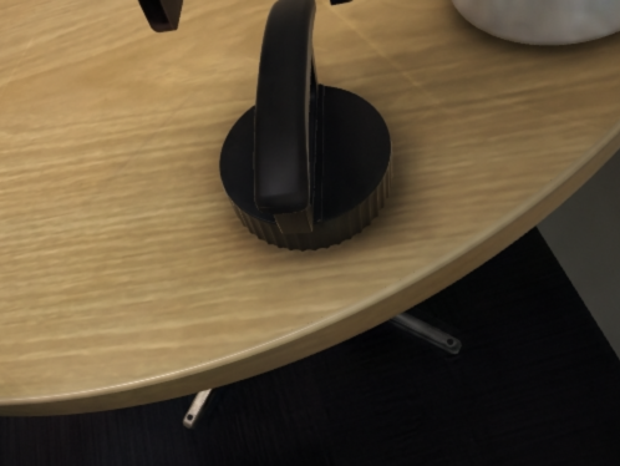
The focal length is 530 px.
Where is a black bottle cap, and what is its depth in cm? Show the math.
Position in the image: (310, 177)
Edges: (220, 174), (356, 94)
Span in the image = √((356 − 220)² + (174 − 94)²) = 158 px
Actual span ≈ 6.4 cm
Distance = focal length × actual span / span in the image = 530 × 6.4 / 158 = 21.5 cm
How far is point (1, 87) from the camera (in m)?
0.310
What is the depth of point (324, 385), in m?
0.852
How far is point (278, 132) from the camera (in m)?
0.161
